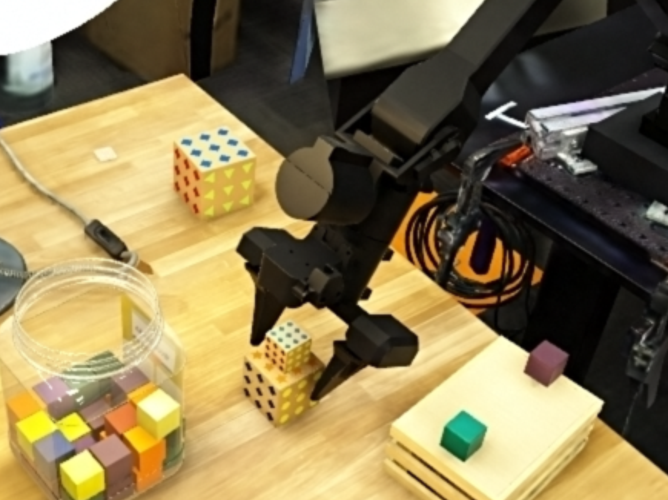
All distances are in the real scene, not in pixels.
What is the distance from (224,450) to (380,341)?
0.180m

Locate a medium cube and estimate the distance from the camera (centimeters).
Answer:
[286,393], 90.1 centimeters

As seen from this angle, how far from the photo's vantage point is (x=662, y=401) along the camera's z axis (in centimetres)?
201.6

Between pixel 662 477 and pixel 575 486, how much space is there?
3.27 inches

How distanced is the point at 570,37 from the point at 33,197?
812 mm

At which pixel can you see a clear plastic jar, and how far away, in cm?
(129, 347), 73.9 cm

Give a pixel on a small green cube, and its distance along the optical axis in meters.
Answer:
(459, 437), 0.833 meters

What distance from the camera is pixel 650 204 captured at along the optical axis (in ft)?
3.897

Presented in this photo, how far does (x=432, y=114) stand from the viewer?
0.826 metres

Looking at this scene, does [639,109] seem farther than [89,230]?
Yes

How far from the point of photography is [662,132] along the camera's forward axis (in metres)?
1.189

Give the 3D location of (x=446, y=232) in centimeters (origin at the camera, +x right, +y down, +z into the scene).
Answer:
(13.3, -2.1, 123.9)

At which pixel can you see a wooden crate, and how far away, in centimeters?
(524, 462), 85.2 centimeters

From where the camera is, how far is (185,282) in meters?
1.063

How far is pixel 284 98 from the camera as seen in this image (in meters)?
2.723

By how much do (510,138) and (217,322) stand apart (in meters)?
0.457

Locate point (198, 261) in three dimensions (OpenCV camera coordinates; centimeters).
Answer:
(-14.5, 1.2, 109.2)

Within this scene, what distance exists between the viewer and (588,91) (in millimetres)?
1398

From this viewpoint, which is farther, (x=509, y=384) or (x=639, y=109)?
(x=639, y=109)

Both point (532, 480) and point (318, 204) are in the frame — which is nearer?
point (318, 204)

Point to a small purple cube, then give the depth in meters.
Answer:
(544, 364), 0.909 meters

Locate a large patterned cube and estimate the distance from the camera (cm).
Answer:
(215, 167), 110.7 cm

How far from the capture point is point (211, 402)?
3.089ft
